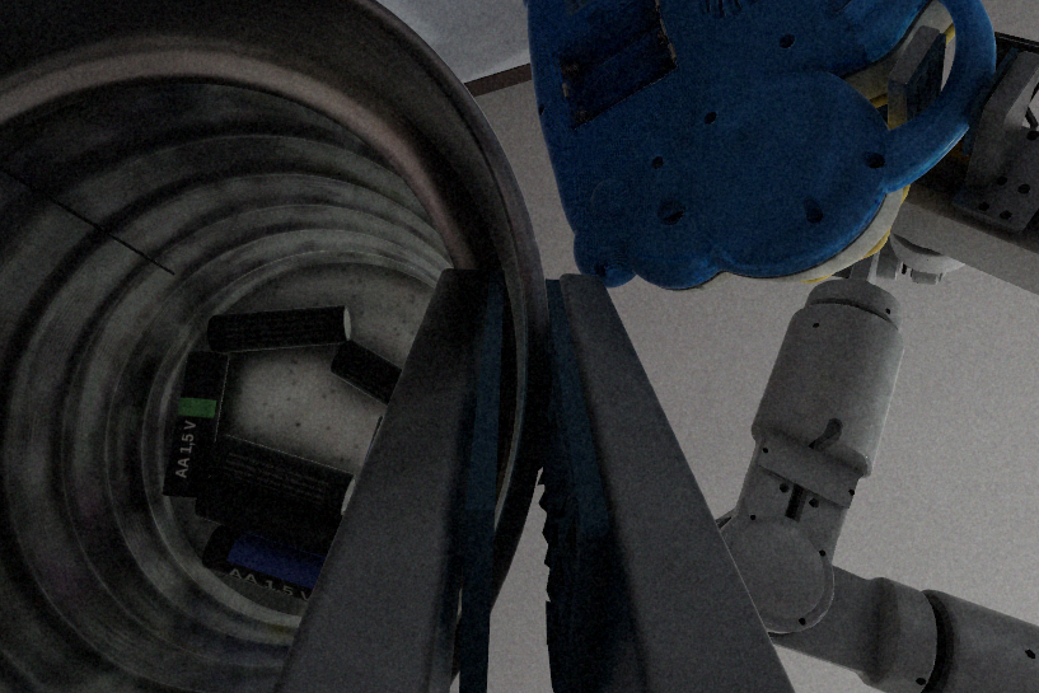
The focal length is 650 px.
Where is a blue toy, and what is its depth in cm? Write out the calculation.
Position in the image: (702, 24)
Endpoints: (531, 71), (986, 12)
Size in the image = √((986 - 531)² + (71 - 12)²) = 459 px
Physical size ≈ 18.3 cm
Distance = focal length × physical size / size in the image = 650 × 18.3 / 459 = 25.9 cm
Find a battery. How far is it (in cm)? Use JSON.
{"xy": [272, 566], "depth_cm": 20.9}
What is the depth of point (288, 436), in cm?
23.5
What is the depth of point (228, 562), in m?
0.210
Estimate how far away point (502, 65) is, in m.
0.686
